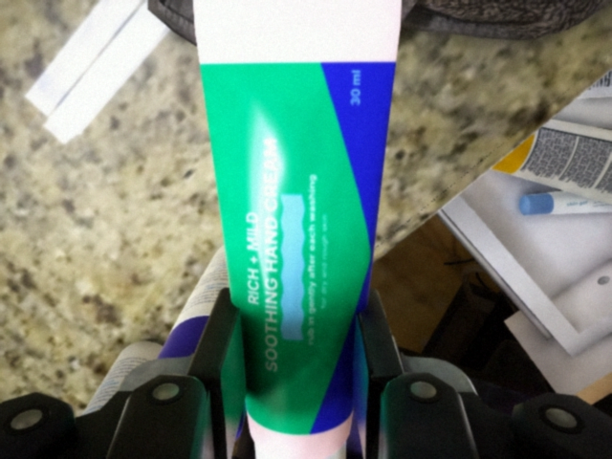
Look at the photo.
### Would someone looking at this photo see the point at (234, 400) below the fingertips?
Yes.

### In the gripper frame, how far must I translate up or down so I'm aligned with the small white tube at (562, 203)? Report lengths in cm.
3.0 down

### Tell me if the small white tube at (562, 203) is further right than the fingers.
Yes.

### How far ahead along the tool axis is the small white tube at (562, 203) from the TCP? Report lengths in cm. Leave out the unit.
23.9

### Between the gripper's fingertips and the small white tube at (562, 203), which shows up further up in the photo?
The small white tube at (562, 203).

